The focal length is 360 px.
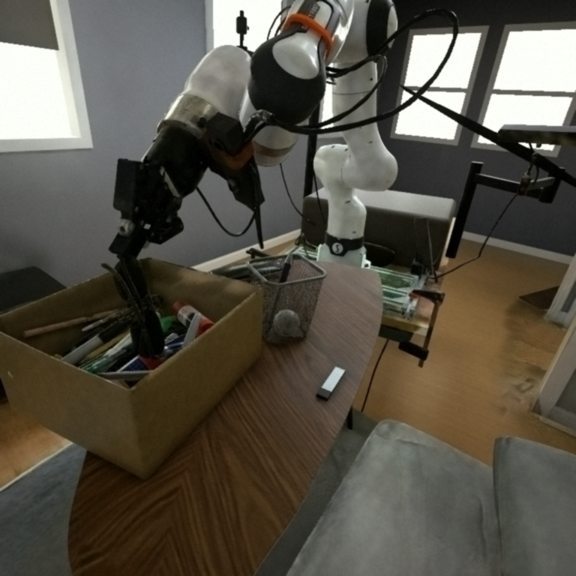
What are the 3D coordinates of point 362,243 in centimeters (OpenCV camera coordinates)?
(22.7, -13.6, 108.5)

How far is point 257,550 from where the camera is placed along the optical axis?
295 mm

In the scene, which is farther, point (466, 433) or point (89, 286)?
point (466, 433)

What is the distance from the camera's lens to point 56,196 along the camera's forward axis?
6.257 ft

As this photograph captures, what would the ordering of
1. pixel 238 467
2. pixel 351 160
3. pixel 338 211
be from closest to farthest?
pixel 238 467 → pixel 351 160 → pixel 338 211

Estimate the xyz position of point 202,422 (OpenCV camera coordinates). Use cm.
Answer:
(-9.8, 15.5, 41.0)

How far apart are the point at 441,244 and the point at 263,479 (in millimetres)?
1119

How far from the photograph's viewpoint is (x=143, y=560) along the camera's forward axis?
0.283 meters

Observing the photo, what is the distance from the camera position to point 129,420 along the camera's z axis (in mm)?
308

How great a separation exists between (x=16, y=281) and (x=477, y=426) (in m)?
2.279

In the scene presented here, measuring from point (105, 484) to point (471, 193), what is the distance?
4.380ft

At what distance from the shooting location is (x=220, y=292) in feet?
1.681

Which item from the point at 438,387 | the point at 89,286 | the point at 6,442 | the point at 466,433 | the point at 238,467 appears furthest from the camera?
the point at 438,387

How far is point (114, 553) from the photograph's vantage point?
286 millimetres

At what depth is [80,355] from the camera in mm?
422

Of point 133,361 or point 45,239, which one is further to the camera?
point 45,239

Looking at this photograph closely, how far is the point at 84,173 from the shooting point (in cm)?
198.0

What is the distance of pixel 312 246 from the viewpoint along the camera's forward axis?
1.260 metres

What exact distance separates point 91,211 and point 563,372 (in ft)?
8.503

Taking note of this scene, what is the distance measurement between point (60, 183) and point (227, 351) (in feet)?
6.462

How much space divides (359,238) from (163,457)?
844 mm

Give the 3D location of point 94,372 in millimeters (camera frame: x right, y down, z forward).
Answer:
(-198, 87, 367)

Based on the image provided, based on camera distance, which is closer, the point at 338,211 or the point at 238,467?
the point at 238,467
